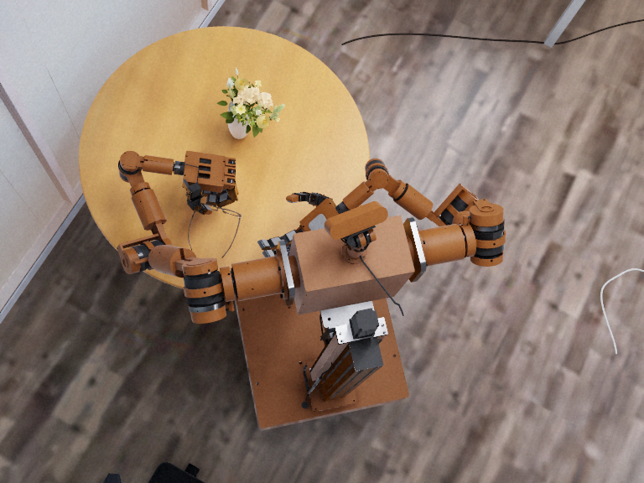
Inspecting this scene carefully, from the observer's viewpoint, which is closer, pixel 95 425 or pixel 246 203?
pixel 246 203

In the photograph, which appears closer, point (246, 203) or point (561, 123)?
point (246, 203)

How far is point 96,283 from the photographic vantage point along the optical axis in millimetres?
3312

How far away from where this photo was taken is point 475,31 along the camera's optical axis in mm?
3863

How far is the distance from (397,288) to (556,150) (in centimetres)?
180.9

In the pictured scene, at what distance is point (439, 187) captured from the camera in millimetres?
3599

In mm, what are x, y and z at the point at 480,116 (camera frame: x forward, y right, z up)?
(3727, 753, 590)

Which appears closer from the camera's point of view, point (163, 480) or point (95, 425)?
point (163, 480)

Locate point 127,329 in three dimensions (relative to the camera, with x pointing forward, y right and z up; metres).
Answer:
(3.267, -0.810, -0.368)

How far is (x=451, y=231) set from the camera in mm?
2165

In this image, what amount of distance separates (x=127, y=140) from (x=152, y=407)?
3.688 feet

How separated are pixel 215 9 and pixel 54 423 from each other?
1991 mm

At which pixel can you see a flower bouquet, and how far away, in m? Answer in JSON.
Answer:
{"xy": [250, 94], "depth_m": 2.493}

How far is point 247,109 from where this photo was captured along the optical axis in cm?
254.4

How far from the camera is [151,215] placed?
7.750 ft

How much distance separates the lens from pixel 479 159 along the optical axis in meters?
3.660

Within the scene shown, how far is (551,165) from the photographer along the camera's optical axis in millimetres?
3689

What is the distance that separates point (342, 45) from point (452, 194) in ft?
4.973
